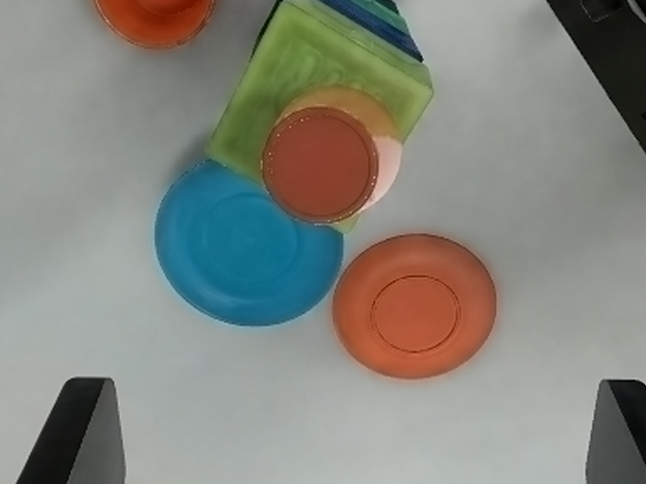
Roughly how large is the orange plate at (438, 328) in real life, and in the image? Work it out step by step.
Actual size ≈ 9.6 cm
Edges: (333, 306), (495, 306)
Apparent size = 495 − 333 = 162 px
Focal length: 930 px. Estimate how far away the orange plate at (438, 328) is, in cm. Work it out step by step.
Depth = focal length × actual size / apparent size = 930 × 9.6 / 162 = 55.1 cm
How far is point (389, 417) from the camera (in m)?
0.590
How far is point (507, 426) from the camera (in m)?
0.594
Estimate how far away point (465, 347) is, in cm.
55.8
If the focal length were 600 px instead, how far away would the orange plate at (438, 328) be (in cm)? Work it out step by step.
Depth = focal length × actual size / apparent size = 600 × 9.6 / 162 = 35.6 cm
